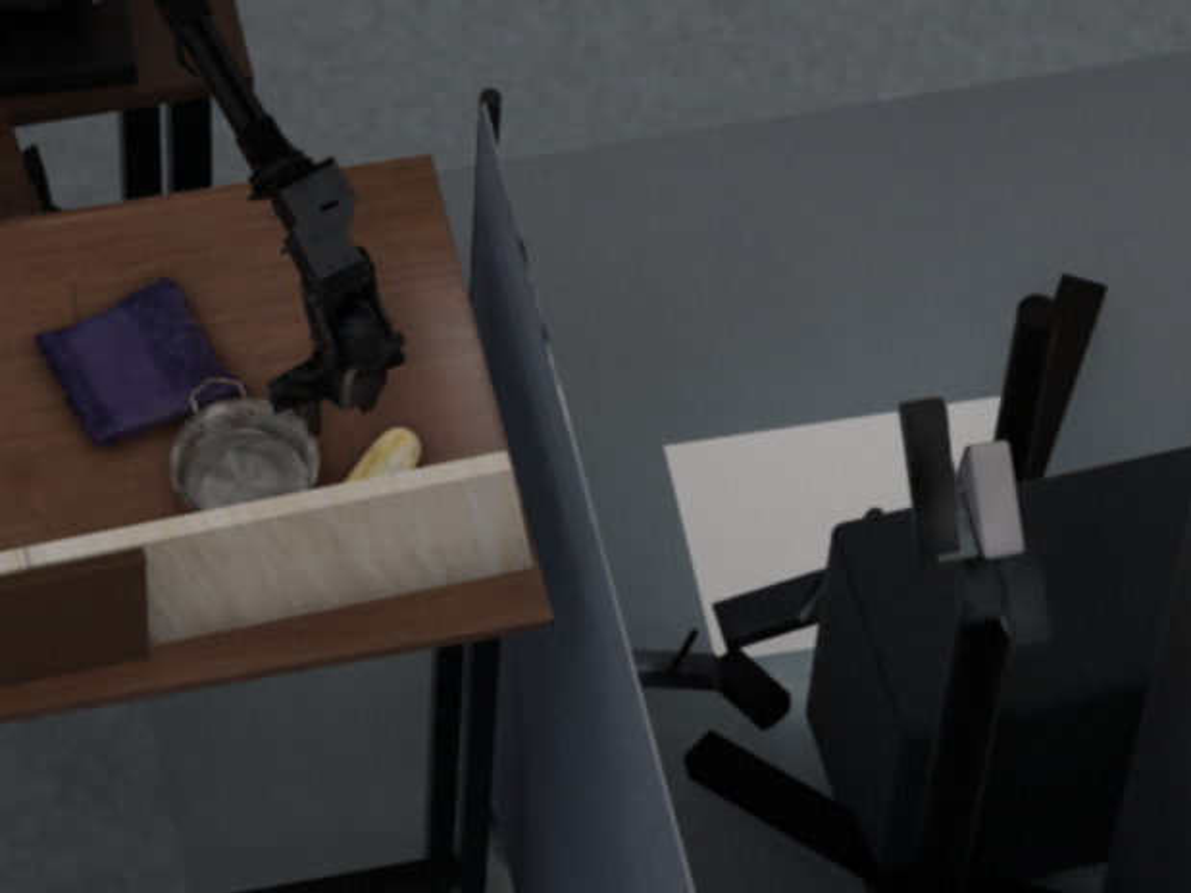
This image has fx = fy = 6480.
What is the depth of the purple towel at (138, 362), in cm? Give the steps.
Physical span ≈ 10.7 cm
Opposite edges: (67, 396), (203, 332)
Apparent span = √((203 − 67)² + (396 − 332)²) = 150 px
Distance = focal length × physical span / apparent span = 6480 × 10.7 / 150 = 462.2 cm
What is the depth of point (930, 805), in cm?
497.1
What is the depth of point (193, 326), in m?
4.54
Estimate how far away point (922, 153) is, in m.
5.57
